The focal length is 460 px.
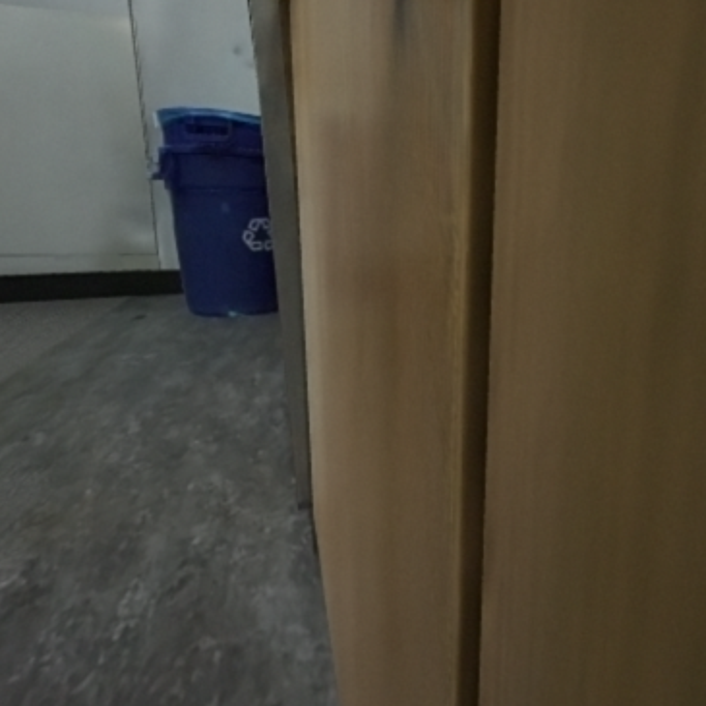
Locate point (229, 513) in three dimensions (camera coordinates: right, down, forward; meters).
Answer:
(-0.184, 0.240, 0.815)

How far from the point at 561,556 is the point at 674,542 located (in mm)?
21

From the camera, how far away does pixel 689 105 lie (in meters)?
0.03

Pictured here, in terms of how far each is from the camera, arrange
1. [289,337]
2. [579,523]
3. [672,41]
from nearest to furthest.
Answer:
[672,41] → [579,523] → [289,337]

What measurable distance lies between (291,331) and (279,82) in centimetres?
27.0

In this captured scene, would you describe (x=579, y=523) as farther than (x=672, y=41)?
Yes

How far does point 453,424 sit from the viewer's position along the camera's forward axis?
0.276 feet

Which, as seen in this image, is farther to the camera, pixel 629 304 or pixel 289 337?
pixel 289 337

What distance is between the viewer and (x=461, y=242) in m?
0.07

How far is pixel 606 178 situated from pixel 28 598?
32.90 inches

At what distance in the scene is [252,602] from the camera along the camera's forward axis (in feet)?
2.13

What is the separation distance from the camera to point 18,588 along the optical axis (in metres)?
0.71

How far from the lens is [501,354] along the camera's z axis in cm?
6.9

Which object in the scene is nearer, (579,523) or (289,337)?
(579,523)

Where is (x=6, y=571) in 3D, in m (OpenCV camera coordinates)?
(-0.453, 0.277, 0.742)

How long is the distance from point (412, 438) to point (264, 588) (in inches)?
24.69

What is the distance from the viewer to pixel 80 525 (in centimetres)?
82.1

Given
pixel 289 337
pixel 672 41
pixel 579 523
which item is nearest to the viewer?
pixel 672 41

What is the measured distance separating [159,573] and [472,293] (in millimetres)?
750

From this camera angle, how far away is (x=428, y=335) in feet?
0.31

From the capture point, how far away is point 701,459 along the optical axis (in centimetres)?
3.6

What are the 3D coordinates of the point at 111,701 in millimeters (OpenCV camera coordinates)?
(-230, 335, 555)
